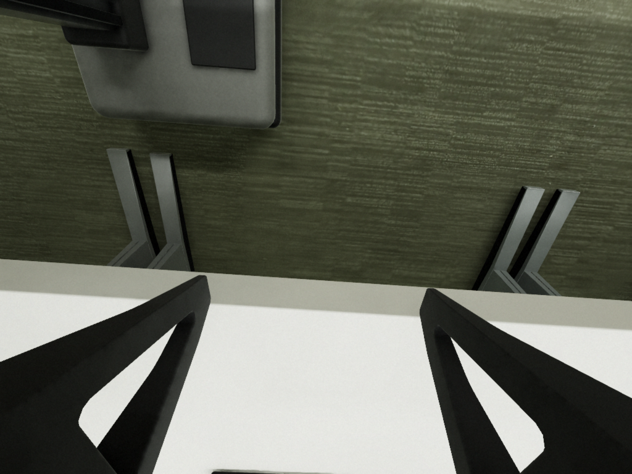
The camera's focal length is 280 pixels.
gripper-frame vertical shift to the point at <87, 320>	Down 0.05 metres.
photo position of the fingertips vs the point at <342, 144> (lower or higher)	Lower.
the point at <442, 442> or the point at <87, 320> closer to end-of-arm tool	The point at <87, 320>.
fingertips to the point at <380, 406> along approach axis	0.03 metres.
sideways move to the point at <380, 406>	Right 0.05 metres.
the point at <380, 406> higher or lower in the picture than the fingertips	Lower.
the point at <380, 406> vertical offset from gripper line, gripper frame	Down 0.15 metres.
